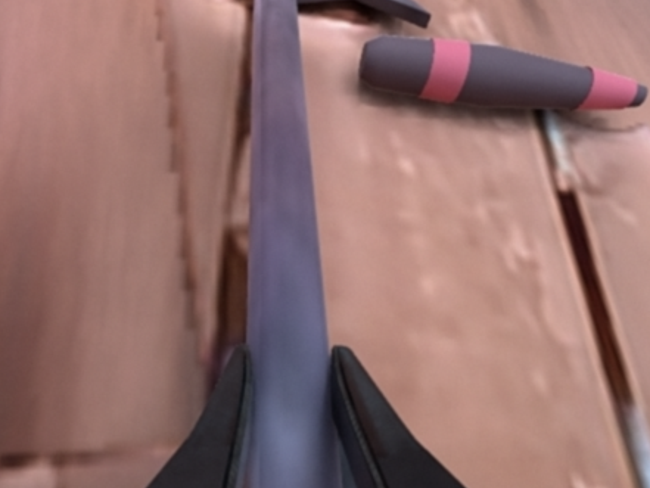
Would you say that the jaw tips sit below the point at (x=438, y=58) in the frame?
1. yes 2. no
1
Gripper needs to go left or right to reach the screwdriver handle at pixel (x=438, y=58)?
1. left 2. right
2
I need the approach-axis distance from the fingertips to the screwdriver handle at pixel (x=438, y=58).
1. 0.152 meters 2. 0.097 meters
1
